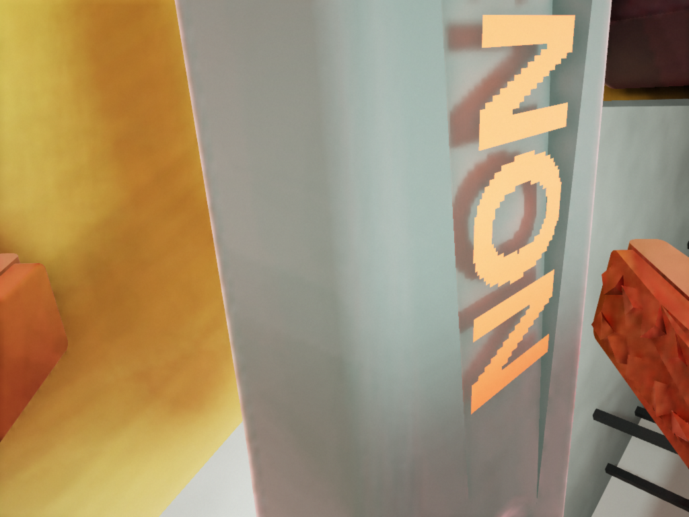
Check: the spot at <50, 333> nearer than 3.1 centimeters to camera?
no
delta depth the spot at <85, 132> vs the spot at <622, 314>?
roughly 4.1 centimeters
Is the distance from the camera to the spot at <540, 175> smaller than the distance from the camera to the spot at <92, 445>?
yes
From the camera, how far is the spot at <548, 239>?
roughly 4.2 centimeters
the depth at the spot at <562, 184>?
roughly 4.4 centimeters
